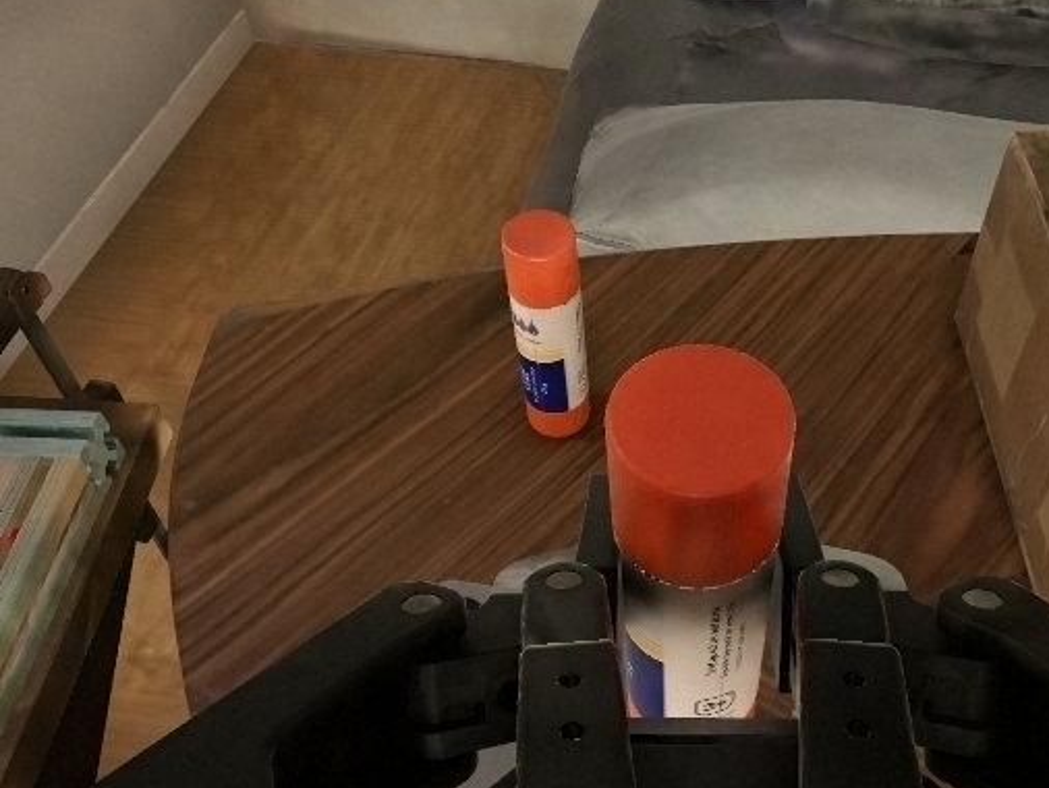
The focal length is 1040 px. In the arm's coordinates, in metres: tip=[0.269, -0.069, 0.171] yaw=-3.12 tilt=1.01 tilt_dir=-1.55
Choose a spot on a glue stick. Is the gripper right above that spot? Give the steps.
Glue stick: pixel (548, 399)
Where the gripper would land: (682, 731)
Offset right in the picture ≈ -0.051 m
Offset up in the picture ≈ 0.157 m
Picture right, in the arm's axes = (cos(yaw), sin(yaw)) = (cos(-3.12), sin(-3.12)) = (-1.000, -0.022)
Picture up, in the arm's axes = (-sin(yaw), cos(yaw)) = (0.022, -1.000)
Move = offset right × picture right + offset up × picture up = -0.051 × (-1.000, -0.022) + 0.157 × (0.022, -1.000) = (0.054, -0.156) m
New position = tip + move = (0.269, -0.069) + (0.054, -0.156) = (0.323, -0.225) m
Distance to move = √(0.054² + (-0.156)²) = 0.165 m
Lined up (within 0.02 m)? 0.165 ≥ 0.02, so no
